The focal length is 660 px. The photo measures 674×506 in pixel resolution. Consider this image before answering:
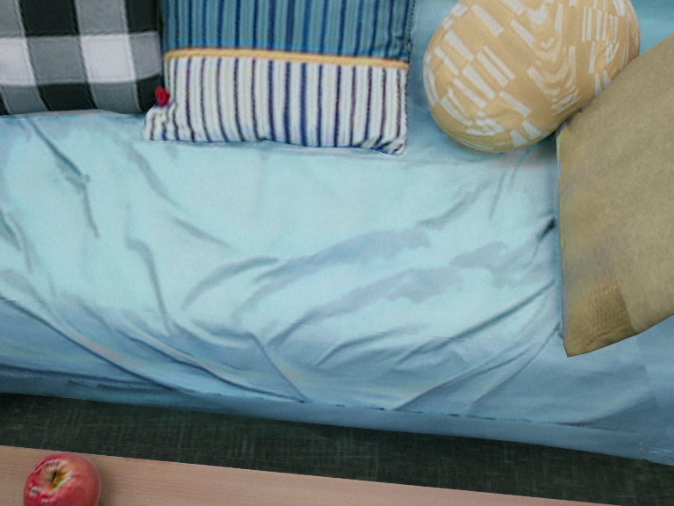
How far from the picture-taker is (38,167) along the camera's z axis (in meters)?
1.090

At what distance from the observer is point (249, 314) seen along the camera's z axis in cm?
92.4

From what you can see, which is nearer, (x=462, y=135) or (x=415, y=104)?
(x=462, y=135)

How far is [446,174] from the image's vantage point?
1069mm

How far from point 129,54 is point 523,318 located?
30.01 inches

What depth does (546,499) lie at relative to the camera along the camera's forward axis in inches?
28.68

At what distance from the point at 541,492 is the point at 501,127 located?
0.685 meters

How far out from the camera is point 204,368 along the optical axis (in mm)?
1010

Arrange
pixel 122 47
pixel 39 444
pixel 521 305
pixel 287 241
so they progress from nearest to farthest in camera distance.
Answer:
pixel 521 305
pixel 287 241
pixel 122 47
pixel 39 444

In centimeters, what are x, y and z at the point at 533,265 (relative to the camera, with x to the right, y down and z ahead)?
(28.4, 1.8, 95.0)

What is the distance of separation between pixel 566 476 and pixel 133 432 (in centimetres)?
83.4

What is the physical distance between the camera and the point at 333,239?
98.4 cm

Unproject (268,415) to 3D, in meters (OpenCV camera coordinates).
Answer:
(-0.114, 0.268, 1.087)

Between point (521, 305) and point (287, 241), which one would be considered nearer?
point (521, 305)

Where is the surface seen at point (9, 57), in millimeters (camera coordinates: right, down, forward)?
(-547, -326, 1095)

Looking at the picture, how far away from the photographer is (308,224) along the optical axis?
1.003 metres

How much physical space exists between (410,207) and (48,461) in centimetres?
60.7

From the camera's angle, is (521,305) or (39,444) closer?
(521,305)

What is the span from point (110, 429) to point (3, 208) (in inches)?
19.71

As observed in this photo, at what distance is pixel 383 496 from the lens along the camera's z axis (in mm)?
732

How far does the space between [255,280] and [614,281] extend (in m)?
0.473

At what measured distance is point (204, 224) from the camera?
1006 millimetres

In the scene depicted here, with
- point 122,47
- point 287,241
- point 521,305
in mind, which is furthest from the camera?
point 122,47
